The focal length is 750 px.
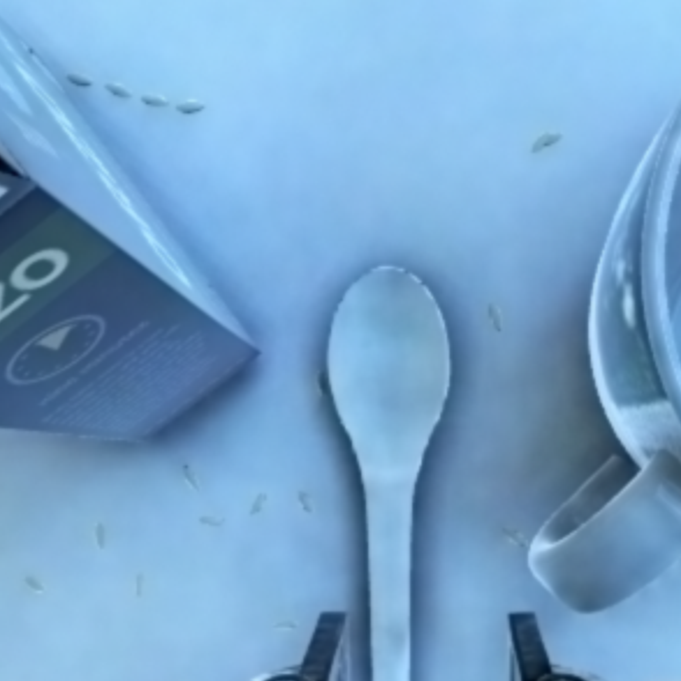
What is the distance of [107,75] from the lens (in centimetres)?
24.4

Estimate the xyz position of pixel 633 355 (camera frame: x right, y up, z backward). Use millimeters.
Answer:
(56, -3, -137)

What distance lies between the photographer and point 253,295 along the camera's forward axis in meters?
0.229

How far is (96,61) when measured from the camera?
24.5 cm

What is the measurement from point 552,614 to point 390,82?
0.534 ft

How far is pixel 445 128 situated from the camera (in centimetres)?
23.0

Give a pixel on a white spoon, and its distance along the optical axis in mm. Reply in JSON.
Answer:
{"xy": [392, 415], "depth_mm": 215}

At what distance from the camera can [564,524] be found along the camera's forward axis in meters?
0.172

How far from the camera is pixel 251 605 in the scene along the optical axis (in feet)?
0.701

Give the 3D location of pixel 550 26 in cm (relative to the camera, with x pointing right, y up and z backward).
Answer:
(6.3, 9.0, -23.1)

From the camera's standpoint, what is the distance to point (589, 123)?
0.225 metres

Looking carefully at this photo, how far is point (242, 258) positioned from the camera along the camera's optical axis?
23.1 centimetres

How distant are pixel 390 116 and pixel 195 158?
0.190 ft
